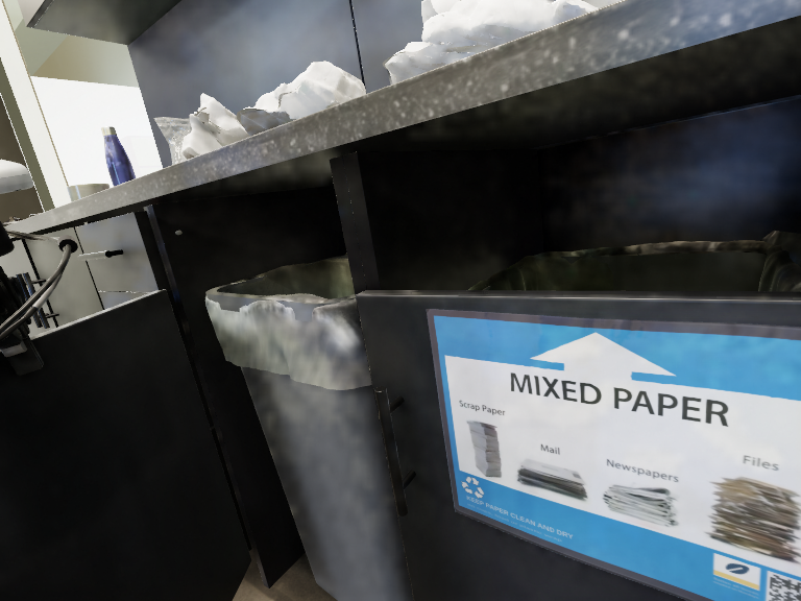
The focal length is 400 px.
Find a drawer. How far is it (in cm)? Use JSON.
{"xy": [123, 260], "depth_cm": 75.6}
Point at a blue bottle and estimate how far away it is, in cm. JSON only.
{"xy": [112, 146], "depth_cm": 127.2}
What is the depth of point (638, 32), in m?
0.23
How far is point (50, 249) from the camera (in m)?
0.99
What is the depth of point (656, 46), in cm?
22.3
